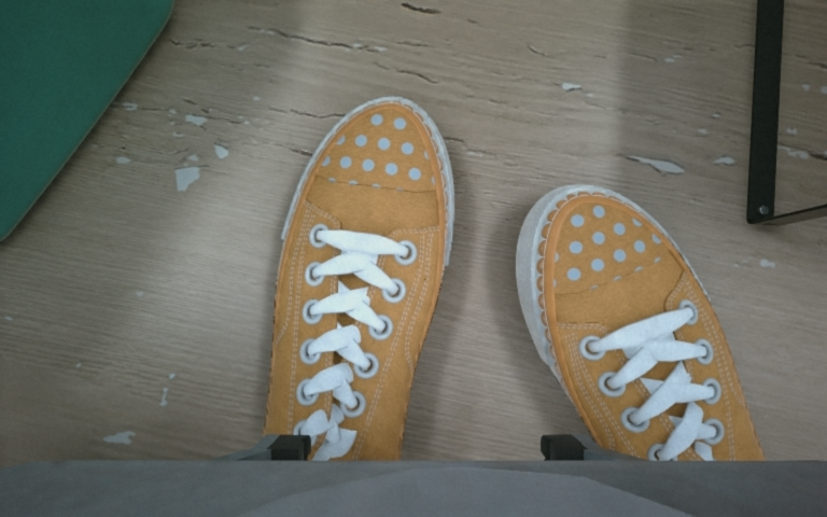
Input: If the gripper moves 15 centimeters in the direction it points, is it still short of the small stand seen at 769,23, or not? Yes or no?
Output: no
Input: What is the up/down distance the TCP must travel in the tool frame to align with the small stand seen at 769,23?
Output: up: 20.7 centimeters
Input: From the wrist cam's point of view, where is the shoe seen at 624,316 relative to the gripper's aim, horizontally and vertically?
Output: right: 9.1 centimeters; up: 4.4 centimeters
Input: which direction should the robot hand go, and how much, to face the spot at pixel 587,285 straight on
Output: right: 7.5 centimeters; up: 5.7 centimeters
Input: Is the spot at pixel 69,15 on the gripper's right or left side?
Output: left
